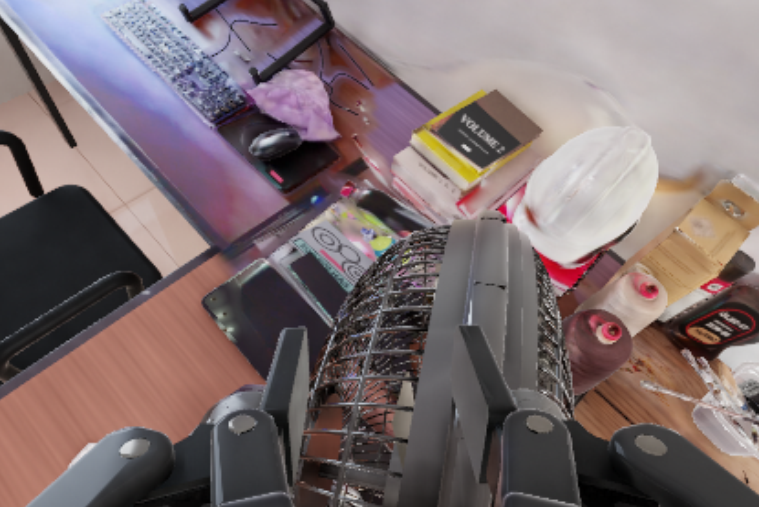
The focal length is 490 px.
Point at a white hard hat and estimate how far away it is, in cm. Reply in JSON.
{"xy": [606, 167], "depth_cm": 80.1}
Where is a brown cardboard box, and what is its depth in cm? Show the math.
Position in the image: (666, 258)
Edge pixels: (667, 227), (711, 278)
Size in the image = √((711 - 667)² + (278 - 227)²) = 67 px
Physical size ≈ 13.0 cm
Distance from the camera = focal length × physical size / size in the image = 490 × 13.0 / 67 = 95.1 cm
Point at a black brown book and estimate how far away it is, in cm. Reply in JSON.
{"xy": [498, 127], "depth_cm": 106.1}
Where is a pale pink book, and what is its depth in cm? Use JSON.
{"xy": [448, 207], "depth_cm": 101.5}
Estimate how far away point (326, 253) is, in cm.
101.2
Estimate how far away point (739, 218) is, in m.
0.889
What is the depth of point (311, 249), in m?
1.012
